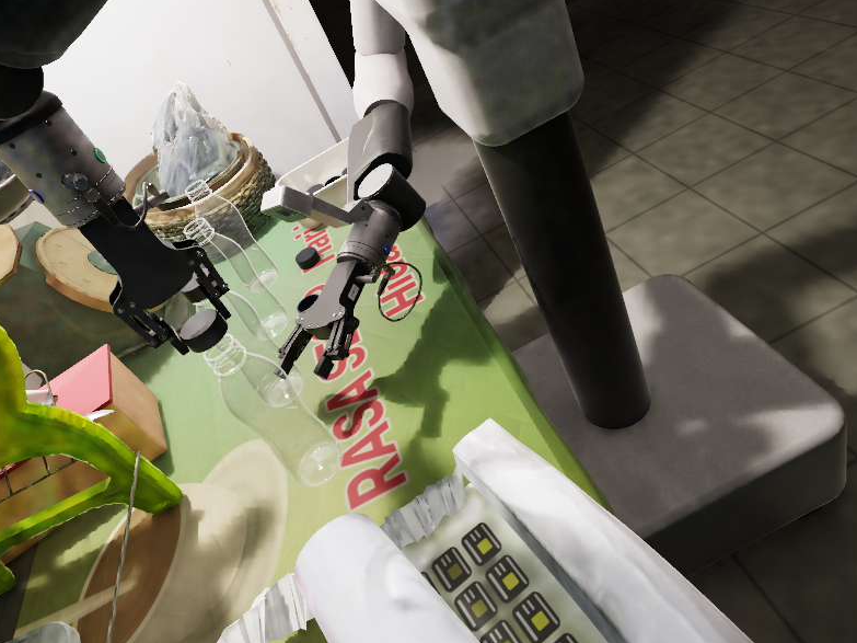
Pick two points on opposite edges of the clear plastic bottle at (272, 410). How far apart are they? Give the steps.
True size ≈ 5.9 cm
Endpoints: (248, 430), (296, 392)
Apparent size = sqrt((296 - 248)^2 + (430 - 392)^2) = 61 px
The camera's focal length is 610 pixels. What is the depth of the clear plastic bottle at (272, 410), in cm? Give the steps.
Distance from the camera = focal length * true size / apparent size = 610 * 5.9 / 61 = 59.0 cm
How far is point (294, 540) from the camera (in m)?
0.637
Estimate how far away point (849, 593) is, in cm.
99.4
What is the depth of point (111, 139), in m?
1.296
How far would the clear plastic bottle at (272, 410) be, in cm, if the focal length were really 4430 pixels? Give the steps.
Distance from the camera = focal length * true size / apparent size = 4430 * 5.9 / 61 = 428.5 cm
